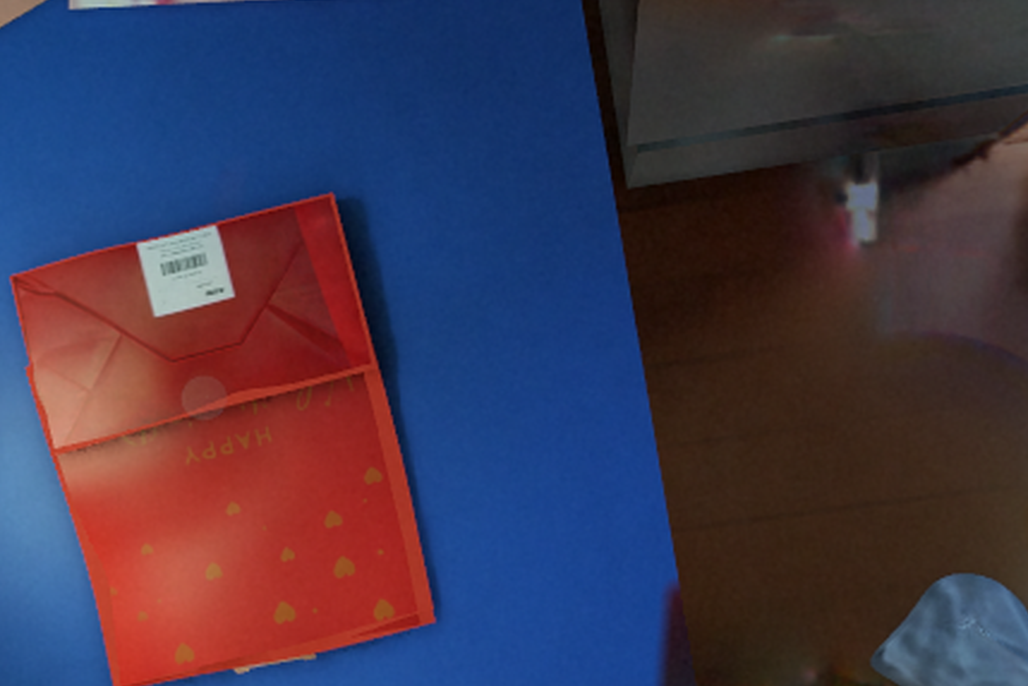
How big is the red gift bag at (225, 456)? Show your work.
Physical span ≈ 23.5 cm
Opposite edges: (167, 235), (279, 661)
Apparent span = sqrt((279 - 167)^2 + (661 - 235)^2) = 440 px
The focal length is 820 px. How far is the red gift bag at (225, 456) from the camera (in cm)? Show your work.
Distance from the camera = focal length * physical span / apparent span = 820 * 23.5 / 440 = 43.8 cm
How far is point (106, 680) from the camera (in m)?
0.448
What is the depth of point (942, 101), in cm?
80.0
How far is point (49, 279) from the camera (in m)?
0.436
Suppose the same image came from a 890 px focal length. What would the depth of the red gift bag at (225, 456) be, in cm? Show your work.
Distance from the camera = focal length * physical span / apparent span = 890 * 23.5 / 440 = 47.5 cm
